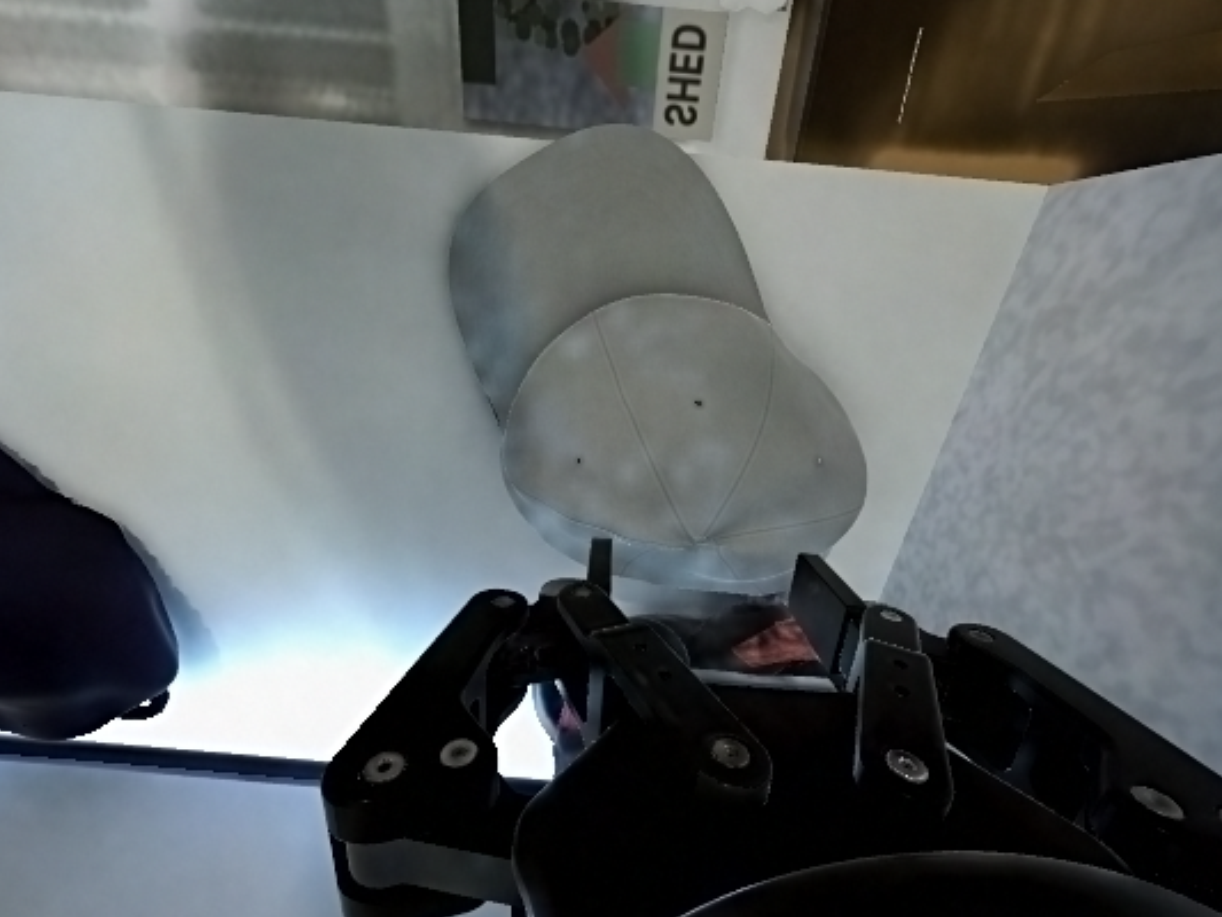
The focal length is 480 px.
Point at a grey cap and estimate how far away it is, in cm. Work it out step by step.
Location: (560, 269)
Edges: (510, 167), (760, 595)
Size in the image = sqrt((760 - 510)**2 + (595 - 167)**2) = 496 px
Actual size ~ 25.1 cm
Distance = focal length * actual size / size in the image = 480 * 25.1 / 496 = 24.3 cm
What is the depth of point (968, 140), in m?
0.310
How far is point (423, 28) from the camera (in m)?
0.329
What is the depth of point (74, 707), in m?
0.332
